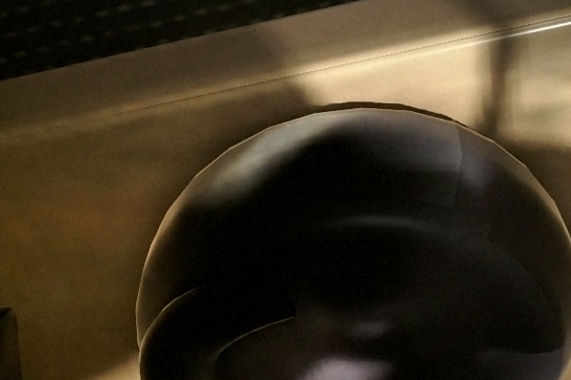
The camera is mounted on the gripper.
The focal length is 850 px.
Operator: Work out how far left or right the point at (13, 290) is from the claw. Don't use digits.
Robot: Sixty-three millimetres left.
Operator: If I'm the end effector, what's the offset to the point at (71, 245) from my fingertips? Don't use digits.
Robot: Forty-nine millimetres left, then three millimetres up, then thirty-six millimetres forward.
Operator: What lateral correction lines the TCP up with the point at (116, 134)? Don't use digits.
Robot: Thirty-seven millimetres left.
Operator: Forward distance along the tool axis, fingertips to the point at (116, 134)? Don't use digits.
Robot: Twenty-seven millimetres.
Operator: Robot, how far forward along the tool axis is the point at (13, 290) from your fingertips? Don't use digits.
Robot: Forty millimetres.
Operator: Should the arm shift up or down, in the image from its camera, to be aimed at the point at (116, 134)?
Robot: Up.
